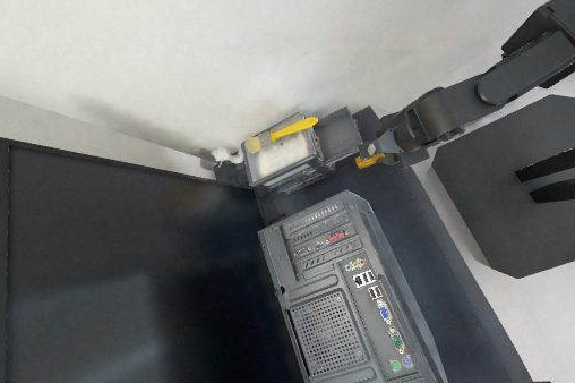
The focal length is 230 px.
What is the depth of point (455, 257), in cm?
53.4
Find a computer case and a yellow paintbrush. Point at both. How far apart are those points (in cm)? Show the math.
Computer case: at (339, 295), depth ≈ 32.4 cm
Yellow paintbrush: at (262, 141), depth ≈ 55.6 cm
Gap across the image ≈ 31.1 cm
Depth gap = 55.6 - 32.4 = 23.2 cm
Distance = √(gap across the image² + depth gap²) = √(31.1² + 23.2²) = 38.8 cm
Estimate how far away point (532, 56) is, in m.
0.306
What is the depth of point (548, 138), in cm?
92.1
